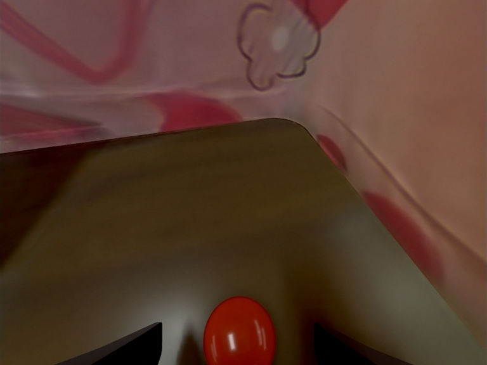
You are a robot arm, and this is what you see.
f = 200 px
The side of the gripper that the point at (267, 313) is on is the right.
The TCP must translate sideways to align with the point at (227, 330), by 6 mm to the left.
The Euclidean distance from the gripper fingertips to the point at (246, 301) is 27 mm.
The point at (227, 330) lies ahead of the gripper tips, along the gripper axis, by 15 mm.
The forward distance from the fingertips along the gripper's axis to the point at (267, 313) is 24 mm.
